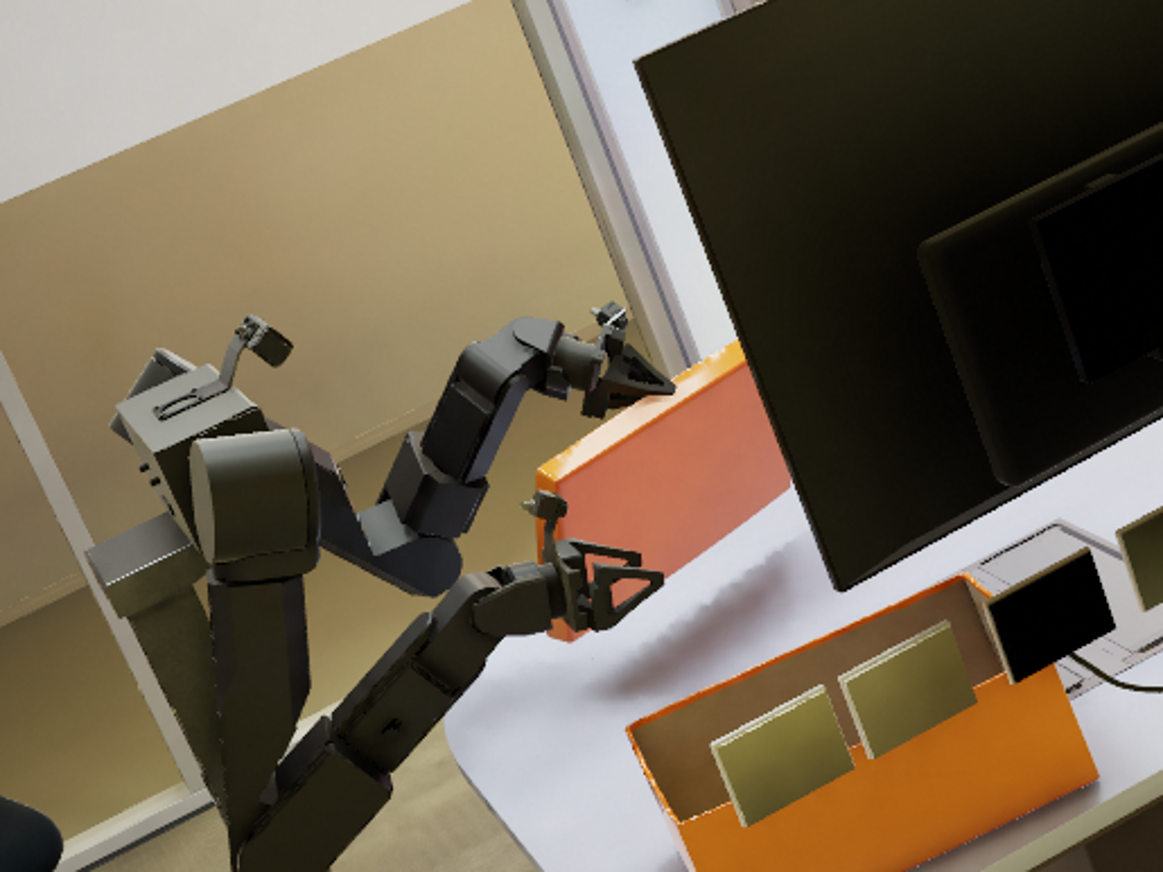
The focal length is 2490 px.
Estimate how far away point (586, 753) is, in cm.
285.1
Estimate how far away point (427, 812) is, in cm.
456.8
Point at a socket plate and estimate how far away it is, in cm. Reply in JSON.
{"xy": [911, 674], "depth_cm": 222.8}
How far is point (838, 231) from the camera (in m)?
2.206
